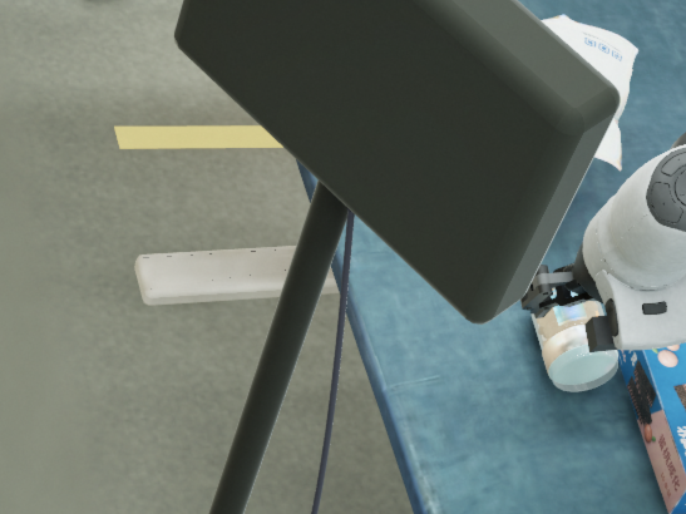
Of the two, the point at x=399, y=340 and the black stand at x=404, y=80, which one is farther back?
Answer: The point at x=399, y=340.
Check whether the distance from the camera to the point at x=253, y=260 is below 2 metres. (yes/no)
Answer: No.
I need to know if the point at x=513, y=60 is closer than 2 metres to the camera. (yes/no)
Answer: Yes.
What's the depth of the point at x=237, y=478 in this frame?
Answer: ~1.35 metres.
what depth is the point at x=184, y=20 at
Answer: ~1.16 metres.
